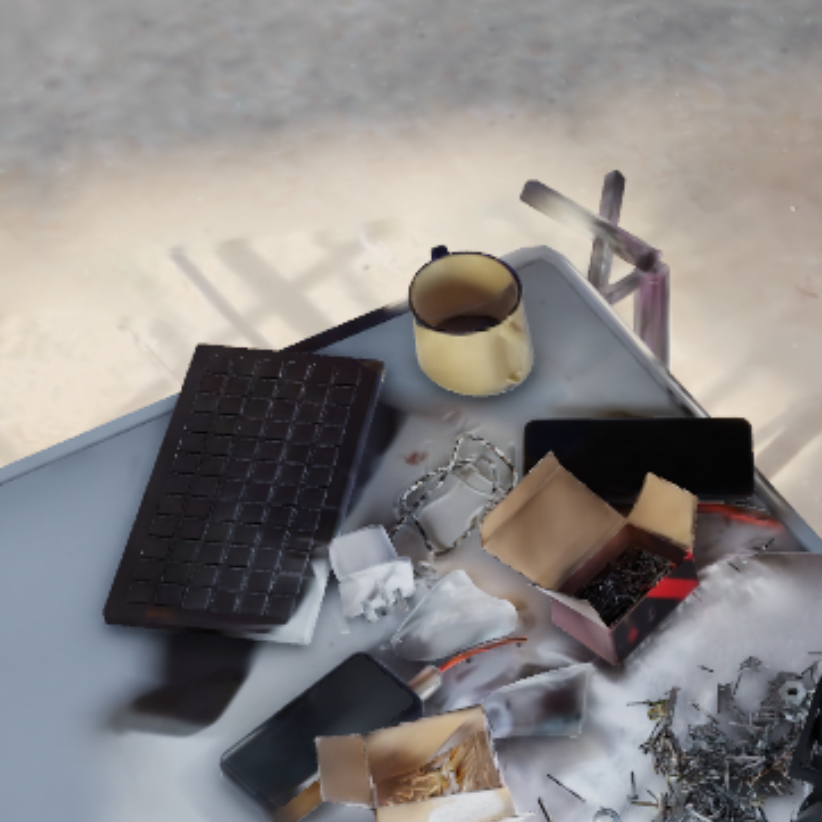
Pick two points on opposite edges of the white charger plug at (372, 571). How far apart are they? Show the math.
Actual span ≈ 5.3 cm
Endpoints: (362, 529), (381, 606)
Apparent span = √((381 - 362)² + (606 - 529)²) = 79 px
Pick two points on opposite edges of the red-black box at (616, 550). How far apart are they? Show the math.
Actual span ≈ 13.5 cm
Endpoints: (533, 467), (674, 608)
Apparent span = √((674 - 533)² + (608 - 467)²) = 199 px
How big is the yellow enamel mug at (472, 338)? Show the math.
Actual span ≈ 10.4 cm
Endpoints: (459, 252), (481, 395)
Apparent span = √((481 - 459)² + (395 - 252)²) = 145 px
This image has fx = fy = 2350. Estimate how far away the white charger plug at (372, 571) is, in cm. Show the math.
Depth = focal length · actual span / apparent span = 2350 · 5.3 / 79 = 157.7 cm
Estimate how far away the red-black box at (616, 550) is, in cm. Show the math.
Depth = focal length · actual span / apparent span = 2350 · 13.5 / 199 = 159.4 cm
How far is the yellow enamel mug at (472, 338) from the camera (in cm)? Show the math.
Depth = focal length · actual span / apparent span = 2350 · 10.4 / 145 = 168.6 cm
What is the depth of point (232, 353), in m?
1.71
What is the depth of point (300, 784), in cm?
146.5
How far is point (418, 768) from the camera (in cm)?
149.1
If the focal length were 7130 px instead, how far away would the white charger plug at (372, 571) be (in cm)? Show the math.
Depth = focal length · actual span / apparent span = 7130 · 5.3 / 79 = 478.3 cm
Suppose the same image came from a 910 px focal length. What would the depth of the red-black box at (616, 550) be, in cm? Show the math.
Depth = focal length · actual span / apparent span = 910 · 13.5 / 199 = 61.7 cm
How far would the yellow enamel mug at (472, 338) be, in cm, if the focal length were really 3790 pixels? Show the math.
Depth = focal length · actual span / apparent span = 3790 · 10.4 / 145 = 271.8 cm
